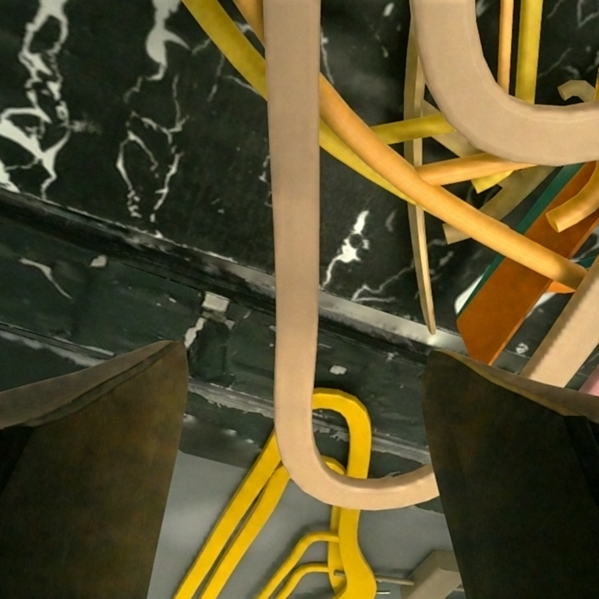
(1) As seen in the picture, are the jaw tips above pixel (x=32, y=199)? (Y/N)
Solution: N.
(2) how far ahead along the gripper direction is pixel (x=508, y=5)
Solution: 63 millimeters from the fingertips.
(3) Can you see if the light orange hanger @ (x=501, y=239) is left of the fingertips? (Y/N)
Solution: N
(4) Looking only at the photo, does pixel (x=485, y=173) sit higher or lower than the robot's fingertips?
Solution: Pixel (x=485, y=173) is higher in the photo.
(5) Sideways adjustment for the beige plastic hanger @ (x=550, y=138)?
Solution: I'd say 55 millimeters right.
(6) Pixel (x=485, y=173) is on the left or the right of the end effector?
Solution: I'd say right.
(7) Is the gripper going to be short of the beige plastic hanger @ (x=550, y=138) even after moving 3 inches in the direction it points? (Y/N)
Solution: N
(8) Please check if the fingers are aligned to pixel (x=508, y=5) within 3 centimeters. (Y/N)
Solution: N
